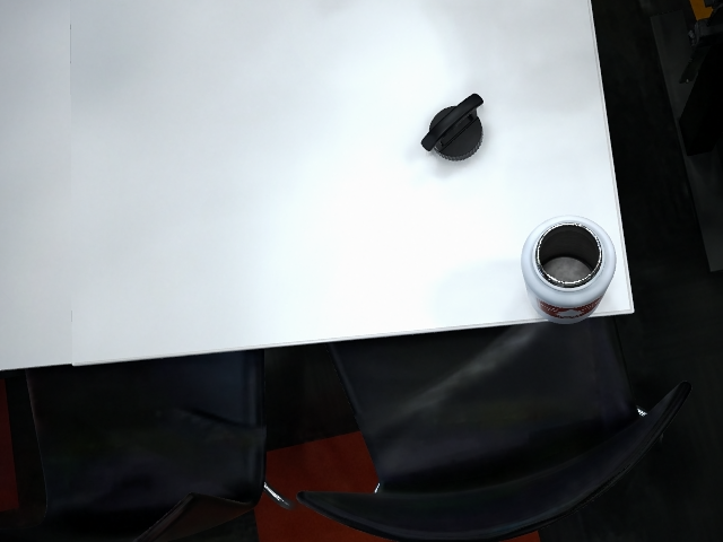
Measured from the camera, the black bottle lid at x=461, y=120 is 92.2 cm away.
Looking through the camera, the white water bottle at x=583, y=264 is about 90.8 cm away.
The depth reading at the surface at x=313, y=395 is 171.7 cm.
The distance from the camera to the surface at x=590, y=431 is 111.7 cm.
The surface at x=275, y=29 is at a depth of 107.2 cm.
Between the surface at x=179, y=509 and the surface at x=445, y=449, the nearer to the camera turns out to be the surface at x=179, y=509.
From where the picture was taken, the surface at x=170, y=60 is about 110.7 cm away.
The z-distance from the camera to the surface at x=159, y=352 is 103.6 cm.
